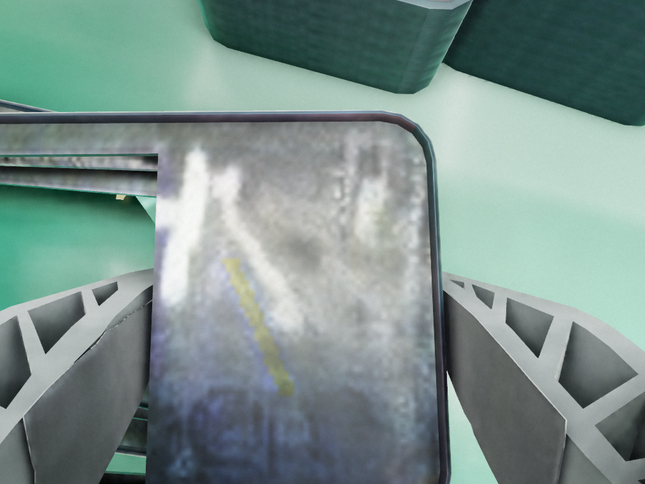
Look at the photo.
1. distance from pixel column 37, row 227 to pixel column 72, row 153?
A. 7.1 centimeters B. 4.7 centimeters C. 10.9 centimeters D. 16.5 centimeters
A
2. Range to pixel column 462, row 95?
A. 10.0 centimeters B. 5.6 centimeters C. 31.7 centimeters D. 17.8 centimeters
D
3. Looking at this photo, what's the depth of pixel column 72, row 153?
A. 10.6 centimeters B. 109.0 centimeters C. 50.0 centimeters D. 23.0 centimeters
A
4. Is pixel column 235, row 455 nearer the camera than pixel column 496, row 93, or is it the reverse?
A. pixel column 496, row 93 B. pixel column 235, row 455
B
